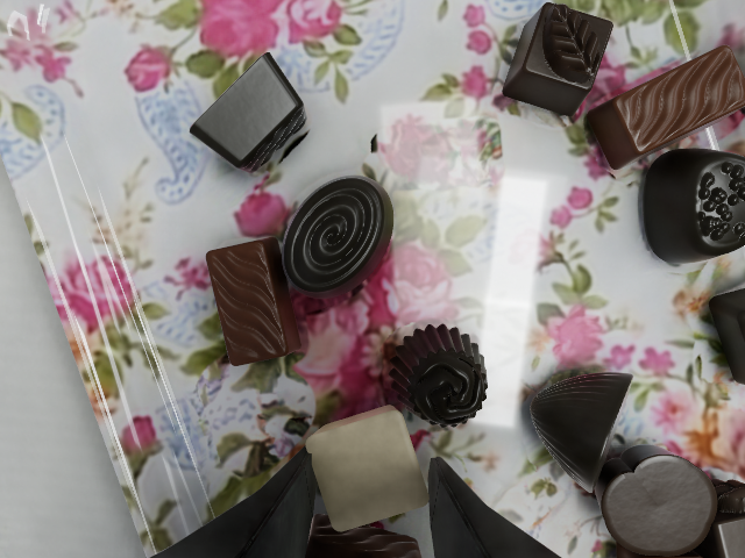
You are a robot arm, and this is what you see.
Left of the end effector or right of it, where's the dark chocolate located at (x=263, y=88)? Left.
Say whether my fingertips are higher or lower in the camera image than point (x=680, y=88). Lower.
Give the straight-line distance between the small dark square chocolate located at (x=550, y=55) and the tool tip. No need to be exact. 11 cm.
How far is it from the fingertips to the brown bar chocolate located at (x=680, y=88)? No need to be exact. 13 cm.
